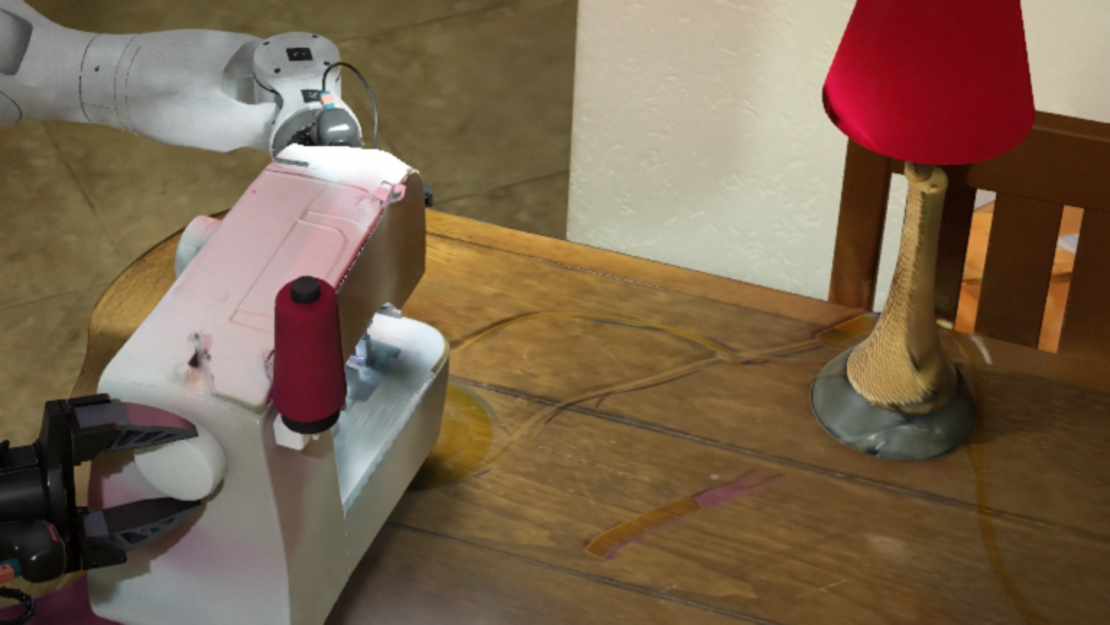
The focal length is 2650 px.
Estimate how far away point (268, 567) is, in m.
1.942
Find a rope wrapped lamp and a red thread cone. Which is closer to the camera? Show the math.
Rope wrapped lamp: pixel (945, 112), depth ≈ 208.9 cm
Red thread cone: pixel (312, 303), depth ≈ 180.4 cm
Depths: 180.4 < 208.9
Closer: red thread cone
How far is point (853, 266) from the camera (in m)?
2.486
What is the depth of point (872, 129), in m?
2.115
